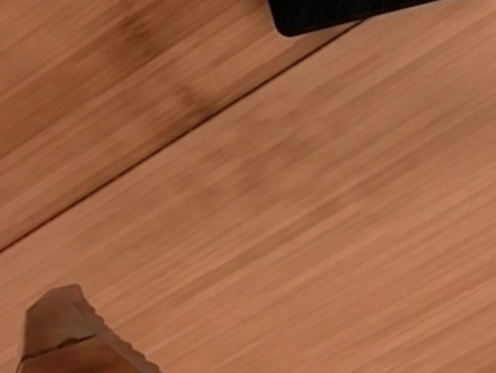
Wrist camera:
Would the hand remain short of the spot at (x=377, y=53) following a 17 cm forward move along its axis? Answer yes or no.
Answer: No.
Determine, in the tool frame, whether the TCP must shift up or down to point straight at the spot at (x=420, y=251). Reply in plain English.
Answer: For pointing at the spot at (x=420, y=251), the required vertical shift in gripper coordinates is down.
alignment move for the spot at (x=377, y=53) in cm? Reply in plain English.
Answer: 0.9 cm to the right and 4.3 cm up, roughly.
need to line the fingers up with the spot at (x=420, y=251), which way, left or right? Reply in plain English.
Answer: Looks like right.
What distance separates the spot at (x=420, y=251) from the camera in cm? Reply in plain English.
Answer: Maybe 30.2 cm.
